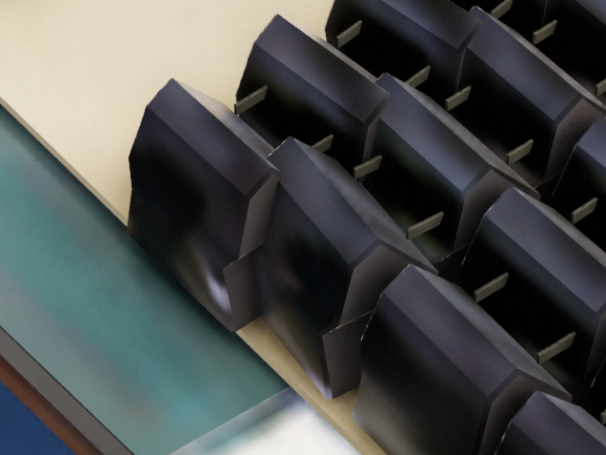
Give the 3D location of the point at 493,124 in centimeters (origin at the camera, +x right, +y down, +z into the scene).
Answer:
(4.5, -2.4, 74.8)

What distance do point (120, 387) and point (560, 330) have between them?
109 millimetres

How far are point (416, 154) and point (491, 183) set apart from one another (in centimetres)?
1.9

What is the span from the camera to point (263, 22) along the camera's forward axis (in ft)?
2.669

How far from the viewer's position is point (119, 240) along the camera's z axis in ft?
2.538

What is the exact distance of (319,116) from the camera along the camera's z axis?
74.3cm

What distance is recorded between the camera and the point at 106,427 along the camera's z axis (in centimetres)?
73.6

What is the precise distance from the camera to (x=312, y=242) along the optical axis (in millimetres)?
715

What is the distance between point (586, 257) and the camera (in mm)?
700

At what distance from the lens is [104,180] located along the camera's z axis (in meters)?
0.779

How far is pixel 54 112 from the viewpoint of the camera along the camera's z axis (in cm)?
79.4

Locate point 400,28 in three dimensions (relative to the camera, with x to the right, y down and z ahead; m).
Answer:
(0.023, -0.048, 0.758)

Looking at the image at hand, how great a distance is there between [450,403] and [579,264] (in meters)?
0.043

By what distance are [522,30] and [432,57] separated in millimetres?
30

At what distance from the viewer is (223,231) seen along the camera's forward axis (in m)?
0.728

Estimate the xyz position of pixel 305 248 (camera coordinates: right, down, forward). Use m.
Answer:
(0.001, 0.005, 0.718)

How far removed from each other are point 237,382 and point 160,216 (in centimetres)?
4.3
